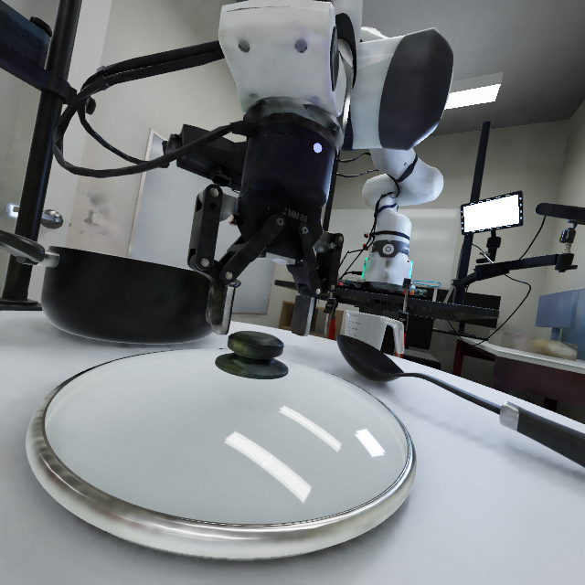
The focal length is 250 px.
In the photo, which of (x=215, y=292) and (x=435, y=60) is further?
(x=435, y=60)

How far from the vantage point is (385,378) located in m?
0.31

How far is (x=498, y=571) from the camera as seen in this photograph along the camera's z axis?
0.323ft

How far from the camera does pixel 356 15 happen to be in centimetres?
19.4

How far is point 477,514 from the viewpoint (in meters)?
0.13

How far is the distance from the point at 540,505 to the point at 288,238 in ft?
0.76

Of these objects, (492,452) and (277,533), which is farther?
(492,452)

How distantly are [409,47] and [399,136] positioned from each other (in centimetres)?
6.9

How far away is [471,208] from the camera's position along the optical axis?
772mm

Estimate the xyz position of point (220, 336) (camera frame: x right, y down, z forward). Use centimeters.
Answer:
(-13.2, 8.2, 46.1)

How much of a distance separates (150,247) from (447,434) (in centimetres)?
194.0

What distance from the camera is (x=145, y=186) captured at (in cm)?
165.2

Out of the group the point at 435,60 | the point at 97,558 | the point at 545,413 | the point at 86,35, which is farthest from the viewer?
the point at 86,35

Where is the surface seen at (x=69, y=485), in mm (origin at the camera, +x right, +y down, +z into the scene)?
(-80, 70, 90)

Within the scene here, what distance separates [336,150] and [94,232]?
5.665 feet

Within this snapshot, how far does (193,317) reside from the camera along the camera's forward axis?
1.119 ft

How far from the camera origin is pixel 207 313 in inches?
7.45

